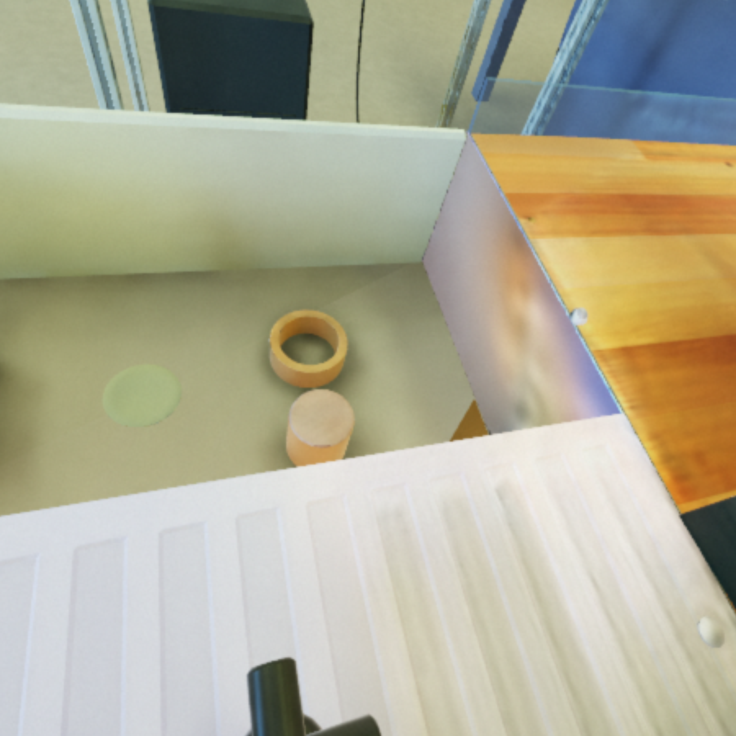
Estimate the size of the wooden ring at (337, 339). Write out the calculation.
Actual size ≈ 4.1 cm
Edges: (308, 311), (308, 387)
Size in the image = 387 − 311 = 76 px
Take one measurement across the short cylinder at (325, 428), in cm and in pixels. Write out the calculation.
Actual size ≈ 2.8 cm
Edges: (287, 428), (352, 428)
Size in the image = 352 − 287 = 65 px
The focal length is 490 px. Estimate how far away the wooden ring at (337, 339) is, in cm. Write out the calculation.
Depth = focal length × actual size ÷ size in the image = 490 × 4.1 ÷ 76 = 26.4 cm
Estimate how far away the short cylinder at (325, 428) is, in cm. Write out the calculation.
Depth = focal length × actual size ÷ size in the image = 490 × 2.8 ÷ 65 = 21.1 cm
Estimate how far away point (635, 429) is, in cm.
16.9
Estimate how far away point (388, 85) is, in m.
1.33
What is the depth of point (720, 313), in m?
0.22
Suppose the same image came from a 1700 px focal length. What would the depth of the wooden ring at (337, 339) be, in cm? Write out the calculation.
Depth = focal length × actual size ÷ size in the image = 1700 × 4.1 ÷ 76 = 91.7 cm
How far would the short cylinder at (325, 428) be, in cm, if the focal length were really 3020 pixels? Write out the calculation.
Depth = focal length × actual size ÷ size in the image = 3020 × 2.8 ÷ 65 = 130.1 cm
